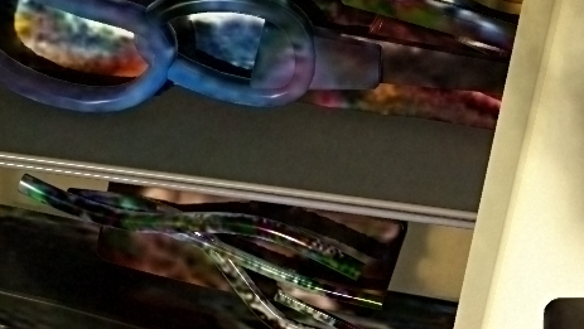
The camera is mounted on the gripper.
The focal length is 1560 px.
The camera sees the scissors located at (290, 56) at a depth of 45cm.
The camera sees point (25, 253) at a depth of 49cm.
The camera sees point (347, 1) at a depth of 44cm.
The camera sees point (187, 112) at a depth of 47cm.
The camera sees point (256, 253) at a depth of 47cm.
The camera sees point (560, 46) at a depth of 24cm.
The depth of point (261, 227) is 45cm.
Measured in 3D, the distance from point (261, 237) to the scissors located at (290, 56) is 5cm.
